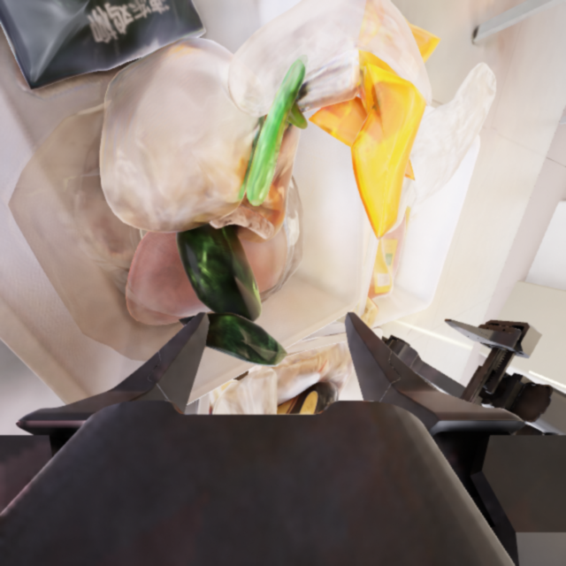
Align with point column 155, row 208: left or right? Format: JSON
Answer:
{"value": "left"}
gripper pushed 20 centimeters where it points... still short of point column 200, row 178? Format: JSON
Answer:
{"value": false}
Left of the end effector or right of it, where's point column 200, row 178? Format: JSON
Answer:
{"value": "left"}
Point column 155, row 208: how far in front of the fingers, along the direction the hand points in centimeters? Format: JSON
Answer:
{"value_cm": 9.7}
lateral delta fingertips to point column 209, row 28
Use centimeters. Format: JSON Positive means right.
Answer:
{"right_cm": -9.0}
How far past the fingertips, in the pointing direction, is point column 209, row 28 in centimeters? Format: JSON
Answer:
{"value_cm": 32.7}
